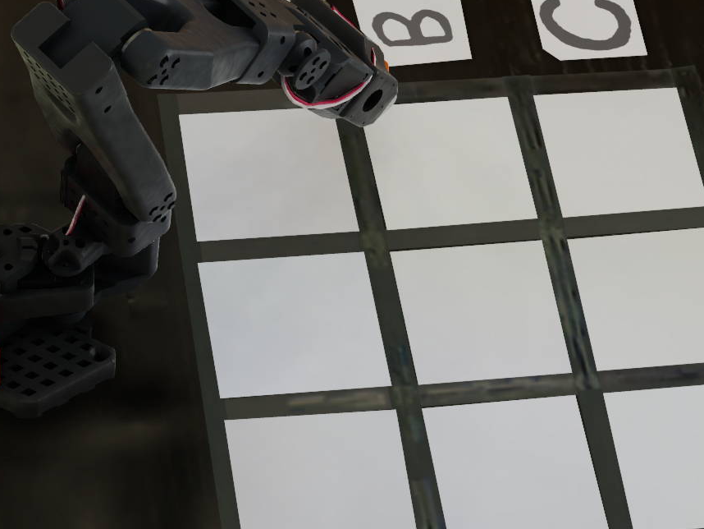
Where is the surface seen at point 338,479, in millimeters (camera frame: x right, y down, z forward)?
(-7, 111, 1512)

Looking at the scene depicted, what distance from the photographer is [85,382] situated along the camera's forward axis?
1.495 meters

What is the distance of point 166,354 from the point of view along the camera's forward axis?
154.5 centimetres

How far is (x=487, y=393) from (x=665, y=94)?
23.6cm

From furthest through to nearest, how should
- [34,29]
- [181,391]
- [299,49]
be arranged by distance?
1. [181,391]
2. [299,49]
3. [34,29]

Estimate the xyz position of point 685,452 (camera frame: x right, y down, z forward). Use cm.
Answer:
(17.7, 9.9, 154.2)

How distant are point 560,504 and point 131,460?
224 mm

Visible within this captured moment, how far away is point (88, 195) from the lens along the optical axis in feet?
4.748

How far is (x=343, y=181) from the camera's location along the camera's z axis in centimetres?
162.0

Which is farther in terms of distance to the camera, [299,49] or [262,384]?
[262,384]

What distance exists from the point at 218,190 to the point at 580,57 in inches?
9.23

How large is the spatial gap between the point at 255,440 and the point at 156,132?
20.6 centimetres

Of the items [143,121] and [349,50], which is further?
[143,121]

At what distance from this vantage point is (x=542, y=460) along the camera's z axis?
153.1 cm

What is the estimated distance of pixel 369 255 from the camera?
1594 millimetres

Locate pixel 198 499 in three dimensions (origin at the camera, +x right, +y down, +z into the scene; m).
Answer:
(-0.079, 0.121, 1.497)

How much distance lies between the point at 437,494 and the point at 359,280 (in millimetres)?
137

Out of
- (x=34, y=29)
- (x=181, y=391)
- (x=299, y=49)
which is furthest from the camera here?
(x=181, y=391)

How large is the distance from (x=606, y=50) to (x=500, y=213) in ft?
0.451

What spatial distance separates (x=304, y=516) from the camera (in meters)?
1.497

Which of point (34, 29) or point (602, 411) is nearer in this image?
point (34, 29)

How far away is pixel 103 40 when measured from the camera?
1.324 meters

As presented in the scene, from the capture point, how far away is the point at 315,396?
153.9 centimetres
